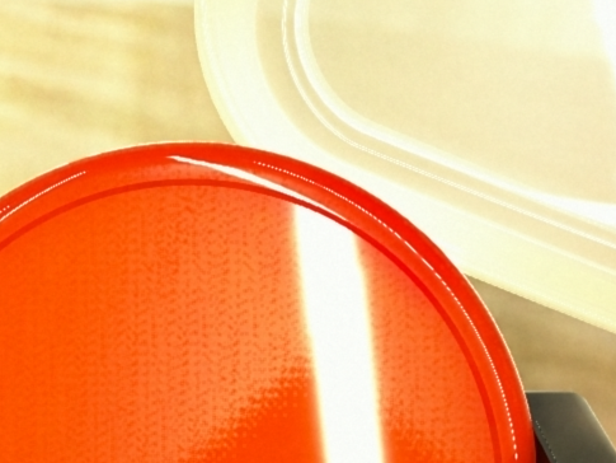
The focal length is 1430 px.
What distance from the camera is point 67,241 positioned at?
120 millimetres

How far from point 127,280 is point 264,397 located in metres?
0.015

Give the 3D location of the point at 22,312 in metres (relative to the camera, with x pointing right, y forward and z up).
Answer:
(-0.024, 0.119, -0.007)

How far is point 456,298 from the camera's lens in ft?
0.402

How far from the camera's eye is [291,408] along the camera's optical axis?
0.121 metres

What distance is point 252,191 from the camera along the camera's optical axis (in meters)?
0.122

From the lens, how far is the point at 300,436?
0.395 feet

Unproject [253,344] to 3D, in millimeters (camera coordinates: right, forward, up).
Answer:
(-5, 121, -9)

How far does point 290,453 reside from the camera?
12.0 centimetres

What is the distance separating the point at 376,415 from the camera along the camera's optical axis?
0.398 feet

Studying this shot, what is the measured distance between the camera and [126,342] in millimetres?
120

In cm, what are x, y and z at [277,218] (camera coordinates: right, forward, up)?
(-0.3, 12.2, 0.1)

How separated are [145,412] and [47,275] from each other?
0.56 inches

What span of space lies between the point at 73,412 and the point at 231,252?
0.062 feet

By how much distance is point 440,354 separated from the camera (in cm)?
12.2

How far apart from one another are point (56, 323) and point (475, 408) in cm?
3.6
